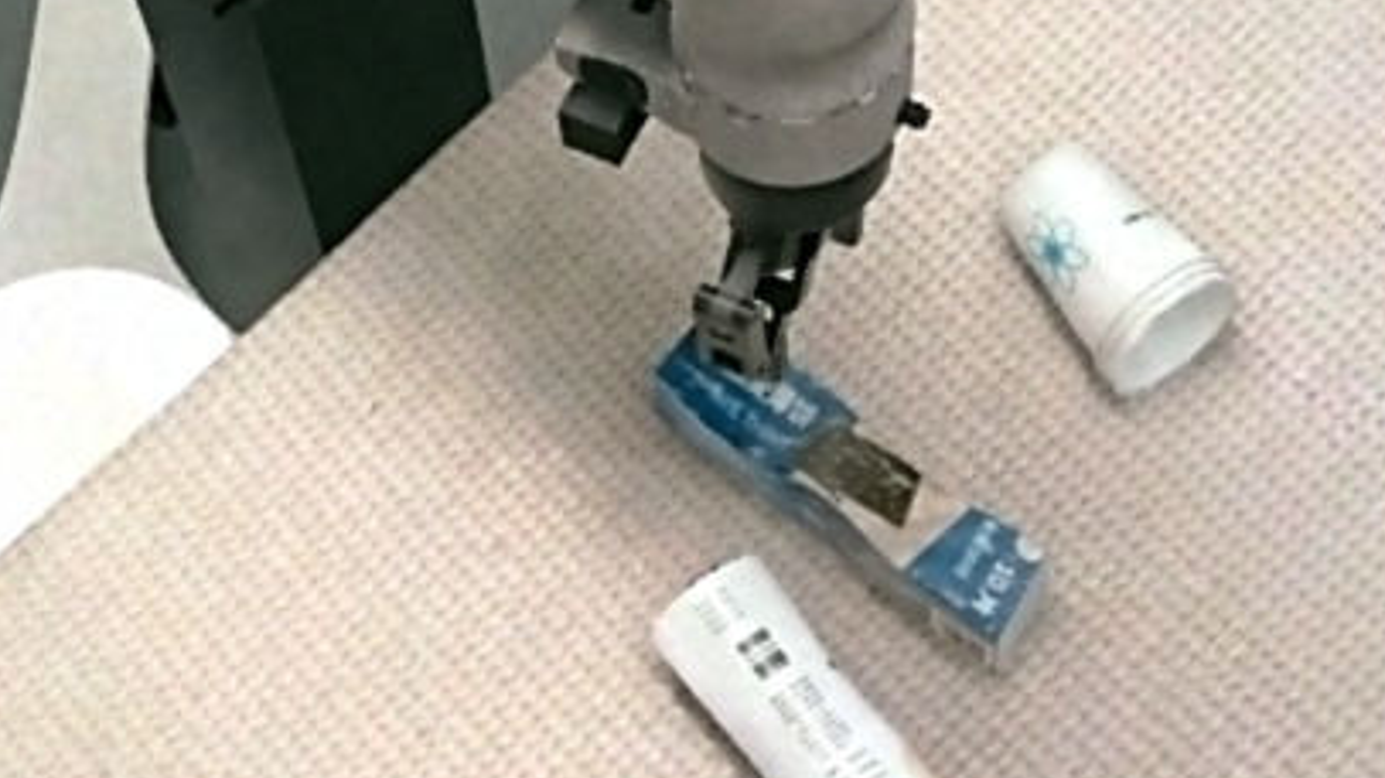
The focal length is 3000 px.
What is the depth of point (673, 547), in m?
1.412
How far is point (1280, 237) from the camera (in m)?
1.425
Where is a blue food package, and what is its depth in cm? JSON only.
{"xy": [840, 458], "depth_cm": 136.3}
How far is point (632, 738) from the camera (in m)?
1.376
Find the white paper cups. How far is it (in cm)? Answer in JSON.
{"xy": [1151, 319], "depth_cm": 135.2}
